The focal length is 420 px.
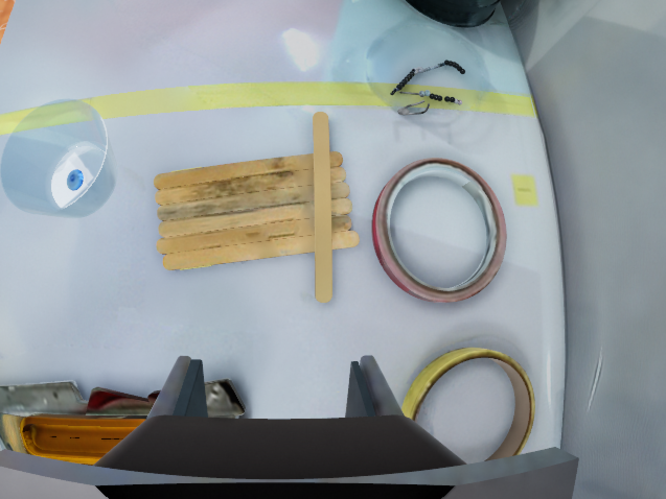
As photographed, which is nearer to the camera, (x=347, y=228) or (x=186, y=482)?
(x=186, y=482)

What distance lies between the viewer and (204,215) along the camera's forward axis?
0.744 feet

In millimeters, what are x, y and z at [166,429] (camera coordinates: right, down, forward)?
(-11, 13, 25)

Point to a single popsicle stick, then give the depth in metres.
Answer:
(325, 281), 0.229 metres

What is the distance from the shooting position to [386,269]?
234 millimetres

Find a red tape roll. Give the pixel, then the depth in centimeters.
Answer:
[462, 292], 23.1 centimeters

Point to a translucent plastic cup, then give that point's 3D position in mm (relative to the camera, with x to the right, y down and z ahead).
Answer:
(38, 160), at (-177, -56, 202)

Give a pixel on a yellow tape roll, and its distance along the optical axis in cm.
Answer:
[410, 408], 21.7 cm

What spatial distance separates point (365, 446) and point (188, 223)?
21.9cm

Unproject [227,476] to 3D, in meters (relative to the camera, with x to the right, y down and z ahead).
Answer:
(-0.005, 0.012, 0.018)

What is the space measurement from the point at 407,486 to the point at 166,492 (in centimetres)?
1.1

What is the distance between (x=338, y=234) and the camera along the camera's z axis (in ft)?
0.77

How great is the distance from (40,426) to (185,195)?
165mm

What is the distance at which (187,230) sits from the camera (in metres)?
0.22

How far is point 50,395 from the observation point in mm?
192

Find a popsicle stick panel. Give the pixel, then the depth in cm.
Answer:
(276, 214), 23.2 cm

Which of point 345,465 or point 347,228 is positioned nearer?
point 345,465

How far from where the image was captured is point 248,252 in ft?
0.75

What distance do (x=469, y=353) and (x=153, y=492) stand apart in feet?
0.75

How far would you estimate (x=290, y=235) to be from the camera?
0.761 ft

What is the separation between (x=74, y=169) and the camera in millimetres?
217
